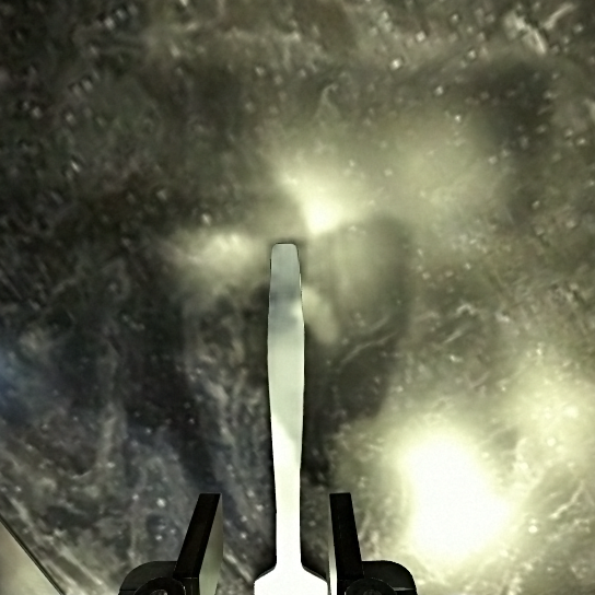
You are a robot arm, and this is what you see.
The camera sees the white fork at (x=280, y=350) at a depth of 15.6cm.
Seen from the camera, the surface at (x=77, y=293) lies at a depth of 15.9cm.
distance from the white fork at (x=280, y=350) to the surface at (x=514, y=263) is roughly 7.5cm
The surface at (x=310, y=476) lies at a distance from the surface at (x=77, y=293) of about 9.5cm.
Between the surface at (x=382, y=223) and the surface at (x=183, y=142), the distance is 6.2cm.
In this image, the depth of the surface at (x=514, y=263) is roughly 15.1cm.
